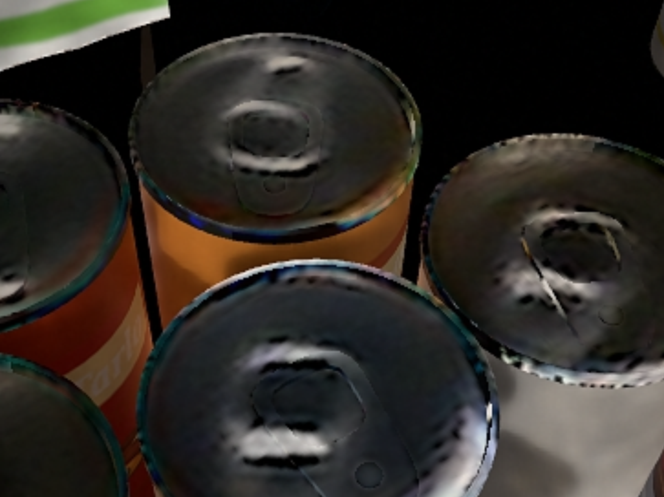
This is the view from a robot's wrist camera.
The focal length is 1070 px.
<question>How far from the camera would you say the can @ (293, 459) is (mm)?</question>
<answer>approximately 152 mm</answer>
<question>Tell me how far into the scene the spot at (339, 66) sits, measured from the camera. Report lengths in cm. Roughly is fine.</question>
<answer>approximately 21 cm</answer>
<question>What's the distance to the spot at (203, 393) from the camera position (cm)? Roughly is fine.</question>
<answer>approximately 16 cm</answer>
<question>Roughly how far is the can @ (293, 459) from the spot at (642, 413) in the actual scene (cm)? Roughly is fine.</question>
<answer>approximately 6 cm</answer>
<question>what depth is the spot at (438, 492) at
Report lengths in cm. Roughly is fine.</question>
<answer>approximately 15 cm</answer>
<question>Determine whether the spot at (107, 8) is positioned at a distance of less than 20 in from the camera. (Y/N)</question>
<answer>Y</answer>
